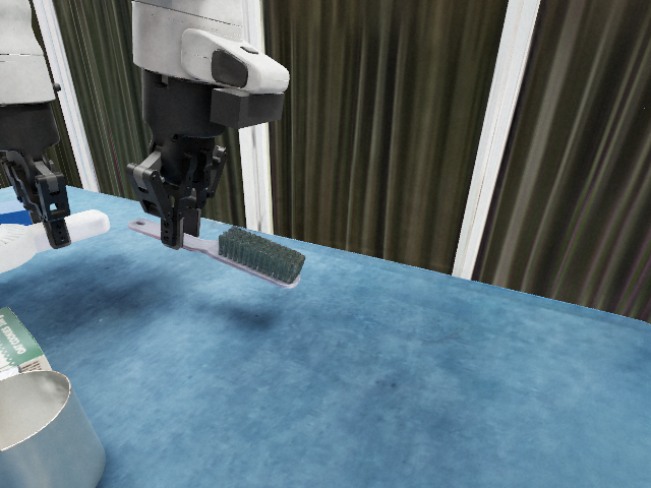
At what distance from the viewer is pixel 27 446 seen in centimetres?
21.1

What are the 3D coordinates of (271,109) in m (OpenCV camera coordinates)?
(-0.051, -0.125, 0.343)

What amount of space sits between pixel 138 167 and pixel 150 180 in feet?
0.052

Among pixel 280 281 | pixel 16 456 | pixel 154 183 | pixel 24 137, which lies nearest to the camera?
pixel 16 456

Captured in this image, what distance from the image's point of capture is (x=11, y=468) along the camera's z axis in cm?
20.9

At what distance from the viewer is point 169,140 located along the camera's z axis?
12.86 inches

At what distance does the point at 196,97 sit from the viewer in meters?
0.314

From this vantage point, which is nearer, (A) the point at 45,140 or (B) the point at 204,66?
(B) the point at 204,66

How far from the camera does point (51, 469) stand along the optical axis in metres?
0.225

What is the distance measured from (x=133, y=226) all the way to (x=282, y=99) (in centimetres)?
21.6

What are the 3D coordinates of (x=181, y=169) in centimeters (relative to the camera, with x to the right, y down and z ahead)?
(-13.8, -7.1, 35.3)

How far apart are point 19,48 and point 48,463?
39.1 centimetres

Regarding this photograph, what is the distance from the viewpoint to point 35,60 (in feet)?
1.284

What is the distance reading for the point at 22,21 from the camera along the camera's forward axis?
1.242 feet

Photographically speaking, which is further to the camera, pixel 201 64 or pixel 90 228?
pixel 90 228

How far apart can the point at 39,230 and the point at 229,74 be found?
346 millimetres

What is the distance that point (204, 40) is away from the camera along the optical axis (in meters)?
0.284

